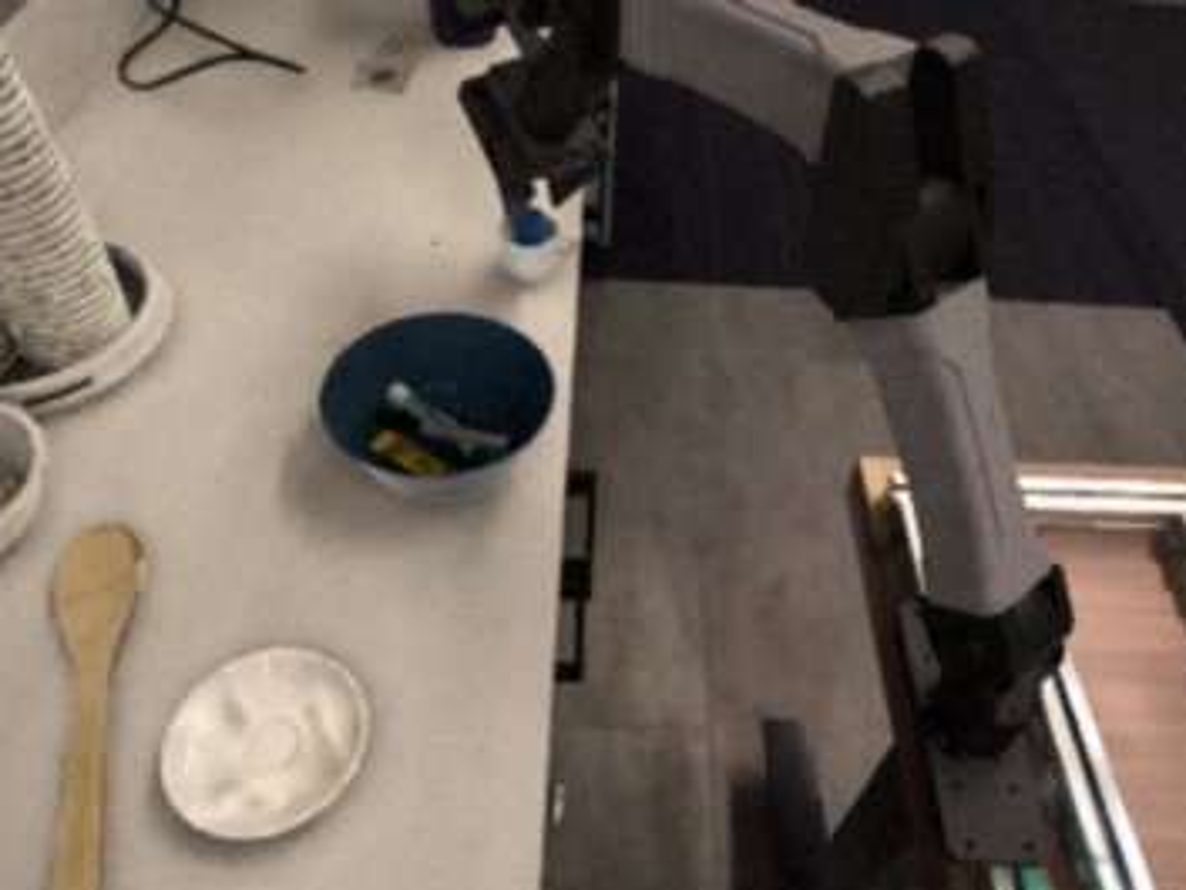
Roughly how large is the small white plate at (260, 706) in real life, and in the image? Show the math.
Actual size ≈ 12.3 cm
Edge pixels: (161, 743), (366, 743)
Apparent size = 366 - 161 = 205 px
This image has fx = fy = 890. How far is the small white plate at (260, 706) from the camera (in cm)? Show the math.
Depth = focal length × actual size / apparent size = 890 × 12.3 / 205 = 53.4 cm
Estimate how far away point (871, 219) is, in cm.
45.3
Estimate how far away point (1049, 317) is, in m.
2.238
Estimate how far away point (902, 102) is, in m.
0.434
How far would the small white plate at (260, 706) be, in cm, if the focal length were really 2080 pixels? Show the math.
Depth = focal length × actual size / apparent size = 2080 × 12.3 / 205 = 124.8 cm
